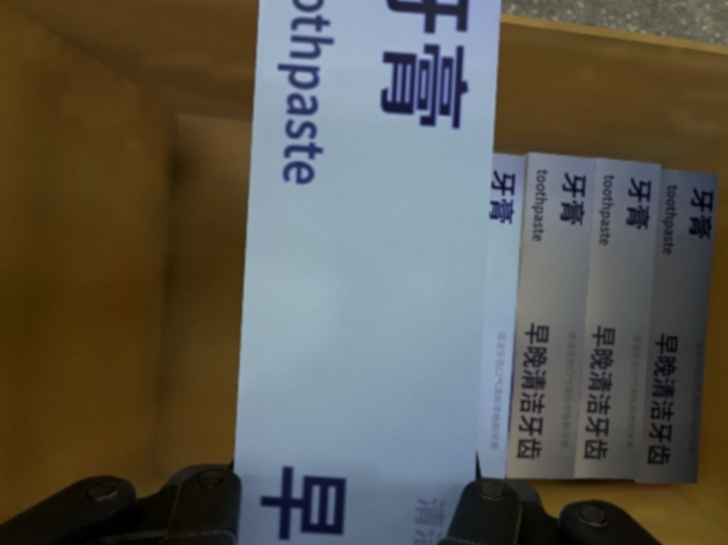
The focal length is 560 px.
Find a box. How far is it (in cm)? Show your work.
Location: (546, 247)
Edges: (541, 477), (559, 155)
Apparent size = √((559 - 541)² + (477 - 155)²) = 323 px
Real size ≈ 22.7 cm
Depth = focal length × real size / apparent size = 560 × 22.7 / 323 = 39.4 cm
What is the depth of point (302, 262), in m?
0.114
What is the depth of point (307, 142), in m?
0.114
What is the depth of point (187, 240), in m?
0.485
